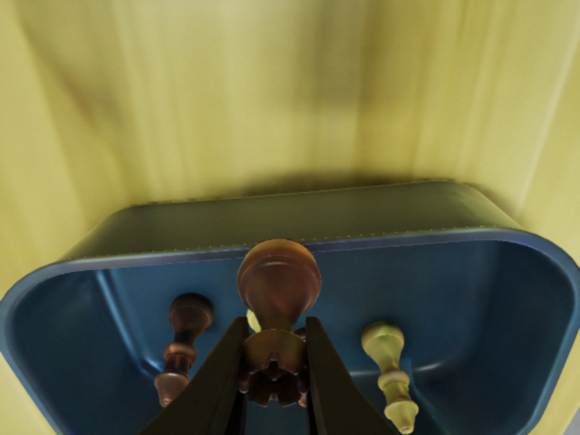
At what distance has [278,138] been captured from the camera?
18.6 cm

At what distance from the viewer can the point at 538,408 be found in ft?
0.650

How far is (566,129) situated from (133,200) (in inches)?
8.30

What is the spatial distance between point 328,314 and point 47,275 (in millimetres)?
151

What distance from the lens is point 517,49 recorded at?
16.7cm

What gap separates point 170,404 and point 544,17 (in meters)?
0.190

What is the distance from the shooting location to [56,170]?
0.633 feet

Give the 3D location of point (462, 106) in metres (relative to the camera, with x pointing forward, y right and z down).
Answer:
(0.179, 0.077, -0.050)

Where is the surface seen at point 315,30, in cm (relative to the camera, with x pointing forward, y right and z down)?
(16.2, 1.0, -7.6)

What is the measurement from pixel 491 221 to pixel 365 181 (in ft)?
0.204

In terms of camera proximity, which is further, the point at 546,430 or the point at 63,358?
the point at 546,430

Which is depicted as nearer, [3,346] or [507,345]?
[3,346]

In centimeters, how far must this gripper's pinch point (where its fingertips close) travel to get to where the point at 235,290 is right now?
12.3

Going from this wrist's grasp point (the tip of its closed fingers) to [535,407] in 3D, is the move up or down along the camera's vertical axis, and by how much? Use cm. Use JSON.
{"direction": "down", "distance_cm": 6.3}

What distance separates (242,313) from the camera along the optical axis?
0.240 m

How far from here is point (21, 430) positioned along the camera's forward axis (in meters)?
0.306

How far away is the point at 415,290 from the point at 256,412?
129 mm

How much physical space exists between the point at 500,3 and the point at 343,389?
0.161 meters

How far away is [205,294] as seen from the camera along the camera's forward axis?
0.231m

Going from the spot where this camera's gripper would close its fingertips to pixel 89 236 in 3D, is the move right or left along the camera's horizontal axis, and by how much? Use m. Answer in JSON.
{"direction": "left", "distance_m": 0.085}

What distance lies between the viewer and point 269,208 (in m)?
0.182

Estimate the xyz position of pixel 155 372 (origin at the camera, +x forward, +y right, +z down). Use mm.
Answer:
(264, -89, 102)

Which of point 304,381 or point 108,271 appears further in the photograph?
point 108,271

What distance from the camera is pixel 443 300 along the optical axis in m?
0.237

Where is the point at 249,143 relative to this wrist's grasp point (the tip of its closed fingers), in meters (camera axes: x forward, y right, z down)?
(0.076, -0.015, -0.066)

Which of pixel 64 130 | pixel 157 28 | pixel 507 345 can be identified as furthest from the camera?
pixel 507 345

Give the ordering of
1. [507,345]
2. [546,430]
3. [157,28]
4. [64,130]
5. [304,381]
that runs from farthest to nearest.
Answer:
[546,430], [507,345], [64,130], [157,28], [304,381]
